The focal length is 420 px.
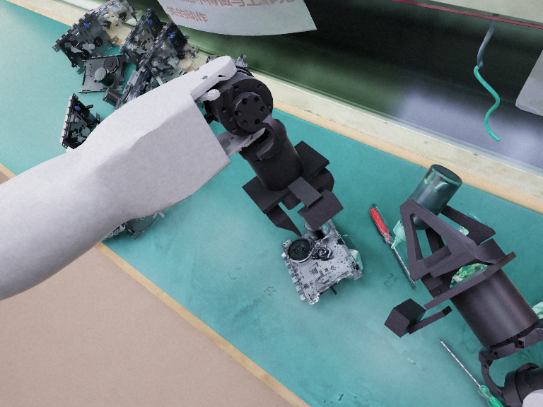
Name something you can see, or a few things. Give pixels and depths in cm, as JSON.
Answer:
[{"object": "dark bottle", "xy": [440, 191], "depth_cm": 41.5}]

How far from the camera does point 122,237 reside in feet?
2.50

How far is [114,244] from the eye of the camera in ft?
2.50

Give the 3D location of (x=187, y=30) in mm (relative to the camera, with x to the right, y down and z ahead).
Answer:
(-190, -390, 947)

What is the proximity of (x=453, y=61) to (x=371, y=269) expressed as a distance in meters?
0.38

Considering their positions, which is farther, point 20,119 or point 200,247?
point 20,119

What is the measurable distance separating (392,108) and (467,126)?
121 millimetres

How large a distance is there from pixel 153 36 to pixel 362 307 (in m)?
0.69

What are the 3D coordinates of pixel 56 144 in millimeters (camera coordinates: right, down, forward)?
(-470, -129, 919)

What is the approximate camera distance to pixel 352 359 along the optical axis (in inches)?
22.05

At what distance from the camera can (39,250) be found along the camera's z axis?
0.40 meters

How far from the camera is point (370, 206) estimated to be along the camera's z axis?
635mm

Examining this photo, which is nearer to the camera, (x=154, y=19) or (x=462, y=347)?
(x=462, y=347)

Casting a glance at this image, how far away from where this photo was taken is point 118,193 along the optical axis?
411mm

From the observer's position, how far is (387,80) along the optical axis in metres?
0.73

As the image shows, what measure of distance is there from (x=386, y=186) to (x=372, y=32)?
1.059 ft

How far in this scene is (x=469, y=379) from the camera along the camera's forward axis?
0.51 meters

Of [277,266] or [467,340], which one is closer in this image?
[467,340]
